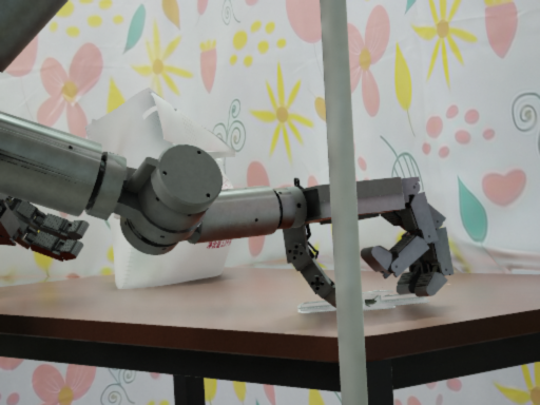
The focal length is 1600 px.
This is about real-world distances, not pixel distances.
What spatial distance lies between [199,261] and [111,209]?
77.9 centimetres

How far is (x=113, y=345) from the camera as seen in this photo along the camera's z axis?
1843mm

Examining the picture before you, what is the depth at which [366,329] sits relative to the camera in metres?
1.524

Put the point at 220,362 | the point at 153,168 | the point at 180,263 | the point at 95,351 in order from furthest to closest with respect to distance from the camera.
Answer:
1. the point at 180,263
2. the point at 95,351
3. the point at 220,362
4. the point at 153,168

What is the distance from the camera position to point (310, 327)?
1571mm

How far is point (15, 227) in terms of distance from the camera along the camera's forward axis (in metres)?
2.204

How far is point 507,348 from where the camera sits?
1.669m

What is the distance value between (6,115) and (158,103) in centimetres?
77.5

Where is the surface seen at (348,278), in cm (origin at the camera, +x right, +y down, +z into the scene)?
(6.4, 6.3, 131.7)

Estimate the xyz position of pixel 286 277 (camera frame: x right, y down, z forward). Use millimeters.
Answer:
(23, 105, 2239)

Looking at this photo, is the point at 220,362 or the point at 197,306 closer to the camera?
the point at 220,362

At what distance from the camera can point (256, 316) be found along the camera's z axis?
1.706 meters

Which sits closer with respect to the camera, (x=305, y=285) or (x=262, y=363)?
(x=262, y=363)

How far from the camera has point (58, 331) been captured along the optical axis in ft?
5.970

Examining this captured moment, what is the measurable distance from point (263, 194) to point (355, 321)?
0.302m

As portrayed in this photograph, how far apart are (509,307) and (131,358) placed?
441mm

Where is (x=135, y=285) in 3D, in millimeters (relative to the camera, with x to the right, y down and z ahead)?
(-185, 114, 2203)

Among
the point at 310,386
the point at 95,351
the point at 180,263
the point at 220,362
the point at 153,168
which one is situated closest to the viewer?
the point at 153,168

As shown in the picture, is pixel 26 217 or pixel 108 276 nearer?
pixel 26 217

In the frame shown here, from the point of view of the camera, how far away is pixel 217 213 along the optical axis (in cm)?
155.9

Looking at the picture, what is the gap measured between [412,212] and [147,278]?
0.647 meters

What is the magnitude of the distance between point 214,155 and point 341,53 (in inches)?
41.05

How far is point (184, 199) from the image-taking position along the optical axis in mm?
1457
